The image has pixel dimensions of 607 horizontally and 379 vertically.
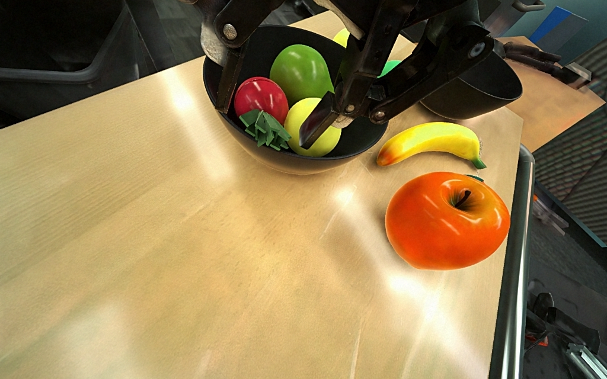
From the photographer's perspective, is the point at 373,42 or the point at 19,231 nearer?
the point at 373,42

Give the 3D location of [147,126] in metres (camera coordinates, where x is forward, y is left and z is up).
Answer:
(0.186, 0.156, 0.063)

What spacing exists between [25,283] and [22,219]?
46 millimetres

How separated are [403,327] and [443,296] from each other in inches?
2.19

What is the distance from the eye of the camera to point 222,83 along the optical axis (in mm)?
98

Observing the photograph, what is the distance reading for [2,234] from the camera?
5.06 inches

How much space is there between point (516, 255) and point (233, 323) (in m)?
0.367

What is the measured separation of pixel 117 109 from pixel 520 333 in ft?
1.603

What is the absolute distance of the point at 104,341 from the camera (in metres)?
0.119

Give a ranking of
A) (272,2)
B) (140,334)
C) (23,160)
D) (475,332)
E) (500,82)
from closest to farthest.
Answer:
(272,2), (140,334), (23,160), (475,332), (500,82)

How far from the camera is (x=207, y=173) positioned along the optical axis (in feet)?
0.593

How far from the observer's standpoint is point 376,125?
0.188 m

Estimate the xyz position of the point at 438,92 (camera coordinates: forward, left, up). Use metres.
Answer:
(0.272, -0.196, 0.142)

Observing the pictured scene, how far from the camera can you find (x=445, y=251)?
4.91 inches

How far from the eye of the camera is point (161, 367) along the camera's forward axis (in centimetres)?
12.0

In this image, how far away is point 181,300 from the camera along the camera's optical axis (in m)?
0.136

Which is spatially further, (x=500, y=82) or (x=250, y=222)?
(x=500, y=82)
